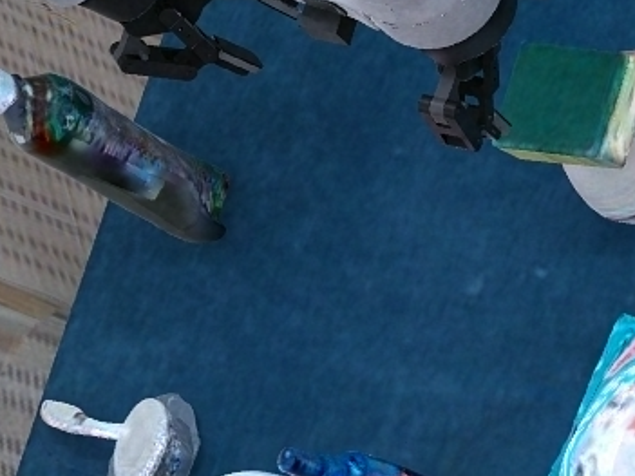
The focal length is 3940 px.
Input: narrower than 0.44 feet, the bottle seen at (152, 180)? True or false?
Output: true
